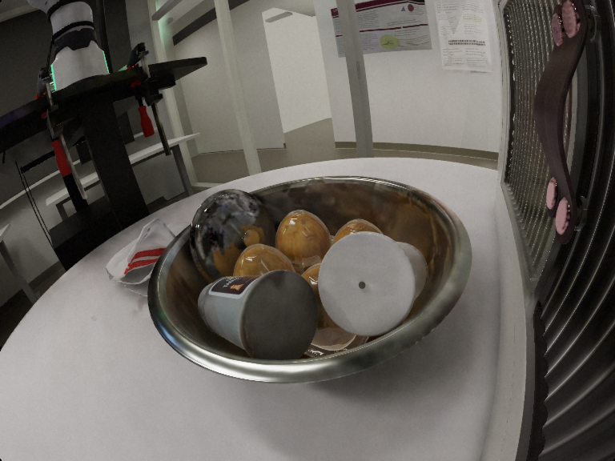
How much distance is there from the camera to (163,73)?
46.4 centimetres

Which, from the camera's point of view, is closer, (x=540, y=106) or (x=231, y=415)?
(x=540, y=106)

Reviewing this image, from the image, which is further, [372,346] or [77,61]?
[77,61]

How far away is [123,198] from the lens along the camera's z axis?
1.581ft

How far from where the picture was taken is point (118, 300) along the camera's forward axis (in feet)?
0.811

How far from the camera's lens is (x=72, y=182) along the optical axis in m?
0.979

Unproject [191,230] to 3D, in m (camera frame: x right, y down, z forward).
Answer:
(-0.085, 0.000, 0.181)

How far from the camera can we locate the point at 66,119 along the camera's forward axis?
0.332 m

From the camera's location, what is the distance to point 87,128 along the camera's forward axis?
14.81 inches

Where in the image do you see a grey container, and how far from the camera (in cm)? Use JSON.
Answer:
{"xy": [279, 300], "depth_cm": 11.2}

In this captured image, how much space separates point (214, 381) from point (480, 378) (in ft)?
0.579

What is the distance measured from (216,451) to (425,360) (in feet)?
0.466

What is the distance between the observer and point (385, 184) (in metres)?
0.210

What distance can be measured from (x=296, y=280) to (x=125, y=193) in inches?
21.62

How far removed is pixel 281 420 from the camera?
12.7 cm

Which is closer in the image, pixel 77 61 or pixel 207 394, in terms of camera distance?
pixel 207 394

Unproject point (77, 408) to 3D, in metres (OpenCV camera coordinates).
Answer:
(-0.191, 0.148, 0.122)

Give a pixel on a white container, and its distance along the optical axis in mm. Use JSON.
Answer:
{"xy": [359, 269], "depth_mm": 107}

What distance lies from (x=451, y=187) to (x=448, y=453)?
363 millimetres
